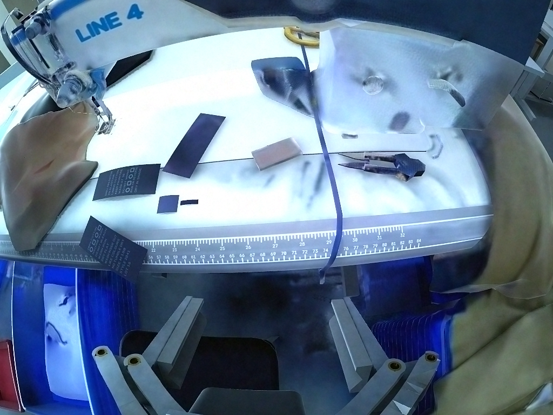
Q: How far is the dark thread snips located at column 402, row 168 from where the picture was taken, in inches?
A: approx. 9.5 inches
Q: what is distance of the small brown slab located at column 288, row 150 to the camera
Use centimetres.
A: approx. 26.7 centimetres
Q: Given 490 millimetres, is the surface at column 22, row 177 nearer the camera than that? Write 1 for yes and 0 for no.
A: 1
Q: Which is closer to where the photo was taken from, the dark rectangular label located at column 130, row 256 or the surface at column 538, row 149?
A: the dark rectangular label located at column 130, row 256
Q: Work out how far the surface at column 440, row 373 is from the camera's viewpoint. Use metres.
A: approx. 0.331 metres
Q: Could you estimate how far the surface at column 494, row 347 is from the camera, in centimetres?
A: approx. 30.2 centimetres
